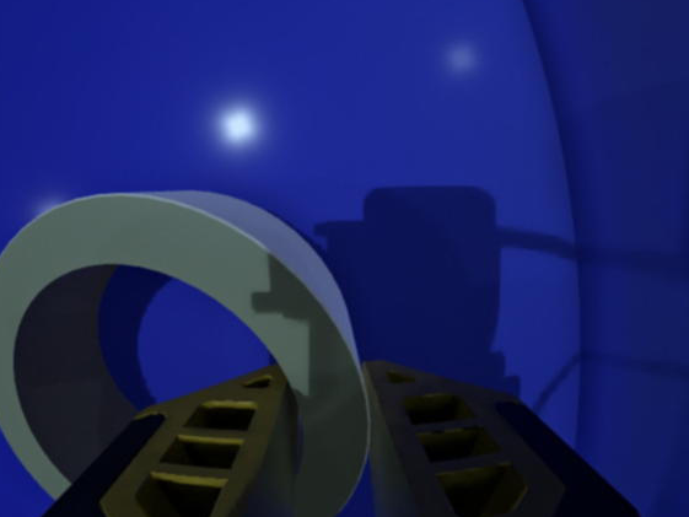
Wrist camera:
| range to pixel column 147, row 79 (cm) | 11.7 |
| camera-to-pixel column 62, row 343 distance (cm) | 9.9 |
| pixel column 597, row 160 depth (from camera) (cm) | 11.0 |
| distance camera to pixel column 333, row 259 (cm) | 13.2 |
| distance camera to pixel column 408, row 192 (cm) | 13.0 |
